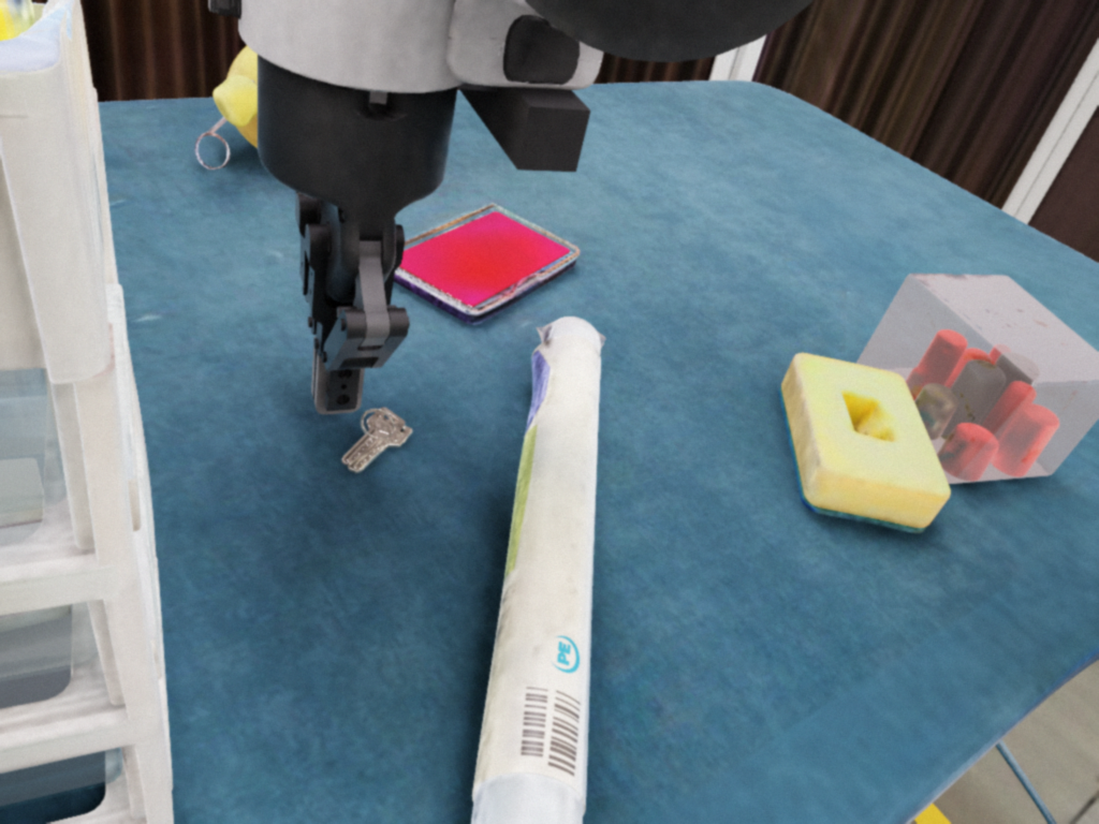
Operator: camera to the long white cylinder distance pls
I need it in centimetres. Just the number.
Robot: 36.2
Operator: Would you say the yellow block is wider than 4 centimeters? Answer yes or no.
Robot: yes
Operator: How far is the yellow block from me, looking through this camera? I need it in centimetres. Just the number.
Robot: 47.1
Operator: Distance of the yellow plush toy at (244, 77) relative to the long white cylinder at (545, 541)? I need it in centimetres. Just the number.
Robot: 39.4
Operator: How far away from the viewer does the flat red case sit? I need it in centimetres. Just the number.
Robot: 59.7
